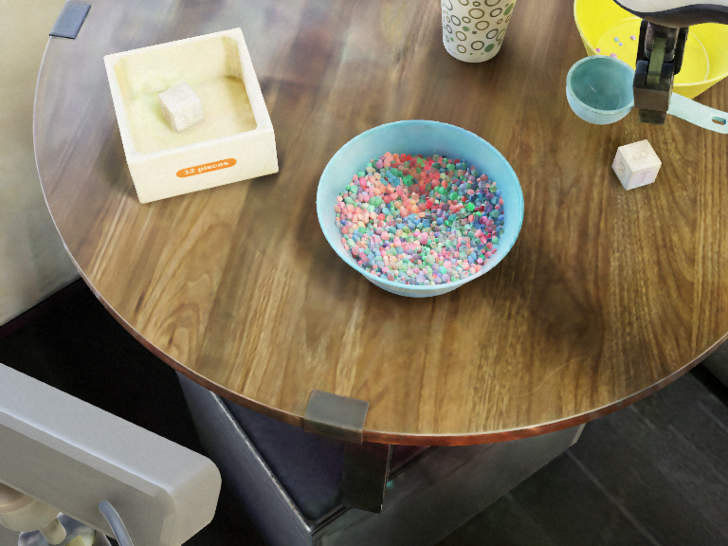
Query: Is the teal scoop at (608, 103) nearer than 56 cm to the camera or not?
Result: no
Query: The pale yellow wooden box at (232, 155) vs the spot at (288, 465): is the first one nearer the camera?
Result: yes
Query: The spot at (163, 367) — depth?
Result: 201.7 cm
Query: How far does the spot at (672, 379) lie from the point of view of this shot?
Result: 89.3 cm
Query: Tell me the distance from the viewpoint to the spot at (353, 64).
Result: 105.9 cm
Query: Which is the more faraway one, the spot at (324, 89) or the spot at (17, 185)?
Result: the spot at (17, 185)
Query: What's the distance to the spot at (124, 42) from the camera position?
Result: 107.4 cm
Query: Estimate, in the real 3D scene, the distance from the spot at (163, 367) to the teal scoop at (608, 103).
Result: 129.4 cm
